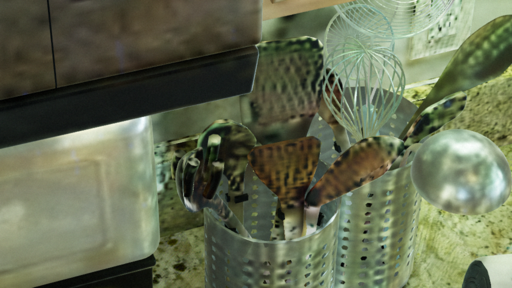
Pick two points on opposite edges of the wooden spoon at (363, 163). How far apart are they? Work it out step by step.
True size ≈ 10.6 cm
Edge pixels: (304, 212), (395, 137)
Size in the image = √((395 - 304)² + (212 - 137)²) = 118 px
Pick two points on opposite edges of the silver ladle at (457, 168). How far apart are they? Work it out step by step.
True size ≈ 8.2 cm
Edge pixels: (432, 135), (490, 211)
Size in the image = √((490 - 432)² + (211 - 135)²) = 96 px
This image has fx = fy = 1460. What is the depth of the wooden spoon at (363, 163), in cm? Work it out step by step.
Depth = focal length · true size / size in the image = 1460 · 10.6 / 118 = 131.2 cm
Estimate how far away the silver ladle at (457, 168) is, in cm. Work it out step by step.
Depth = focal length · true size / size in the image = 1460 · 8.2 / 96 = 124.7 cm
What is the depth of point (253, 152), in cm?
123.8
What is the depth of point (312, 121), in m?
1.376
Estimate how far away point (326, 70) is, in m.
1.296
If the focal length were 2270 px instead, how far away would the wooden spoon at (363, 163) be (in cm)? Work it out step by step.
Depth = focal length · true size / size in the image = 2270 · 10.6 / 118 = 203.9 cm
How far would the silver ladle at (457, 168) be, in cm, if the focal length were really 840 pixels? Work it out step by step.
Depth = focal length · true size / size in the image = 840 · 8.2 / 96 = 71.7 cm
